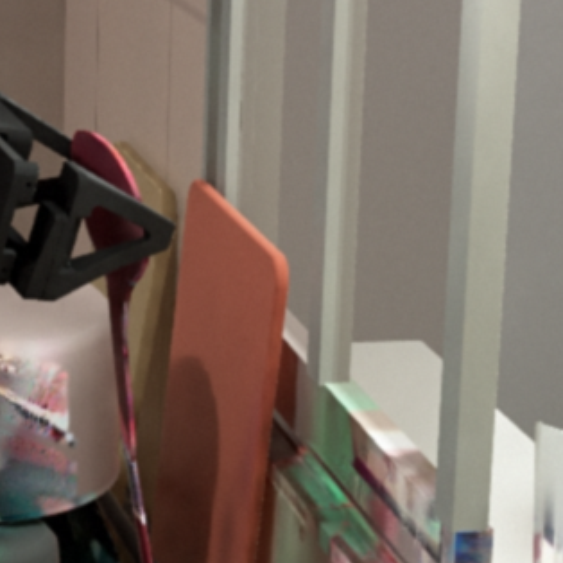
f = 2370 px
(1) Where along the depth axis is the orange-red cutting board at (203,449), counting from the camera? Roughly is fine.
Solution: 5 ft
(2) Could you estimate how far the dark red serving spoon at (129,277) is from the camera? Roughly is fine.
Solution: 4 ft
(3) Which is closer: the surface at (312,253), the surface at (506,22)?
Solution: The surface at (506,22)
